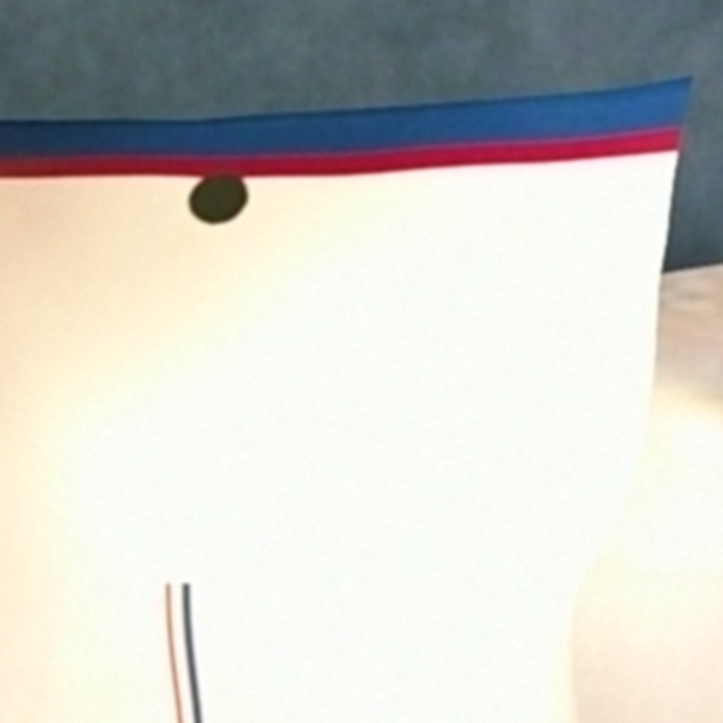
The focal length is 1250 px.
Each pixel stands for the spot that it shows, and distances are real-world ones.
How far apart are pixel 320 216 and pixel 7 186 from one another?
0.132 feet

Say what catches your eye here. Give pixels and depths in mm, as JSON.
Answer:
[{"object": "white printed bag", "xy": [178, 544], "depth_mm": 148}]

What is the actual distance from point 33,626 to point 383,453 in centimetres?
4.6

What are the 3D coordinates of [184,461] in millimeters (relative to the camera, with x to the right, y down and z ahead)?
(-21, 12, 150)

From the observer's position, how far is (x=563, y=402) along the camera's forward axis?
0.16 metres

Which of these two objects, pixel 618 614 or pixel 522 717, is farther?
pixel 618 614

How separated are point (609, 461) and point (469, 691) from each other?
33 millimetres

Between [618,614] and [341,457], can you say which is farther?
[618,614]

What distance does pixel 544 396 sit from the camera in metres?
0.16

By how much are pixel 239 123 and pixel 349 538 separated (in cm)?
5.6

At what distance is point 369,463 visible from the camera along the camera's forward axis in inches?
5.99

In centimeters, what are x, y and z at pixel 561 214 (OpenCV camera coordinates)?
(2.5, -1.9, 15.8)

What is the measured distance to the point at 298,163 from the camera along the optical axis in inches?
6.34

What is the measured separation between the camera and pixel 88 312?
6.13 inches

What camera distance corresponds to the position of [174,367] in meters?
0.15

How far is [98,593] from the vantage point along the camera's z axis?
0.15 m

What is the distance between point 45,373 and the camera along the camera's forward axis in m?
0.15
